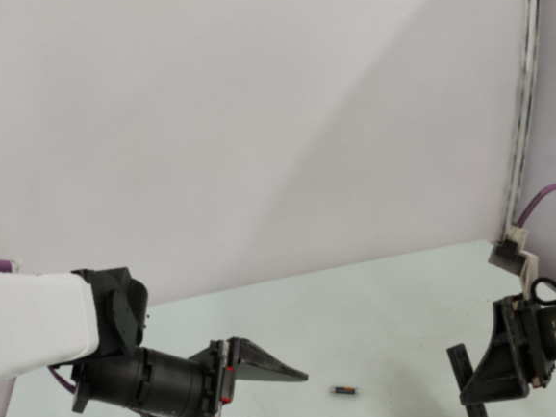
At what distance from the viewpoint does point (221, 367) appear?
1.153 ft

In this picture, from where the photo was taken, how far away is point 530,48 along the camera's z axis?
2.676ft

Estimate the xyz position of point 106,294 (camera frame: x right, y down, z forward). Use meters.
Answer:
(-0.126, 0.057, 0.293)

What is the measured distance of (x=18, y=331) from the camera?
0.591ft

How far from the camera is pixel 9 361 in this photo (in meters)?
0.166

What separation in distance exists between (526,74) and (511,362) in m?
0.750

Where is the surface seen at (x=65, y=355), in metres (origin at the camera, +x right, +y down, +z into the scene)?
(-0.128, 0.080, 0.223)

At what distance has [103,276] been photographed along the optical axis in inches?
11.56

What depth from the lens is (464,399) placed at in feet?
1.283

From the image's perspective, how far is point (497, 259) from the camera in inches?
15.95

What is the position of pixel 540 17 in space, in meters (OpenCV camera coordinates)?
(0.559, -0.466, 0.790)

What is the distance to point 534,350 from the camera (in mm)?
341

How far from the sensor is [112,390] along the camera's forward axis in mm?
317
